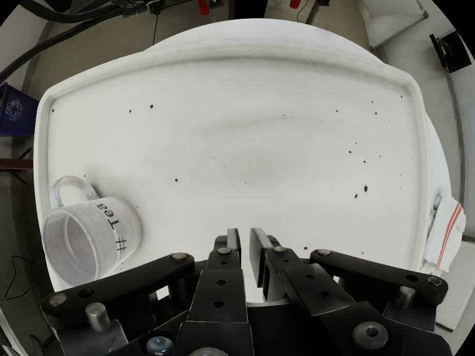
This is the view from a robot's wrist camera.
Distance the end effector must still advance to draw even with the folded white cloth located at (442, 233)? 7.9 cm
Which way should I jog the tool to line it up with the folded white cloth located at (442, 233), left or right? right
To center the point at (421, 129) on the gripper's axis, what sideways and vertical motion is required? right by 31.8 cm and up by 13.1 cm
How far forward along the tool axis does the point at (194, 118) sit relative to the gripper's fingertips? 10.1 cm
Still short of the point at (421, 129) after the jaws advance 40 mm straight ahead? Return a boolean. true
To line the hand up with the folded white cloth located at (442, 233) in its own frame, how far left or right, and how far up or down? right by 42.3 cm and down by 6.0 cm
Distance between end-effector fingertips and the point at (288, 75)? 21.1 cm
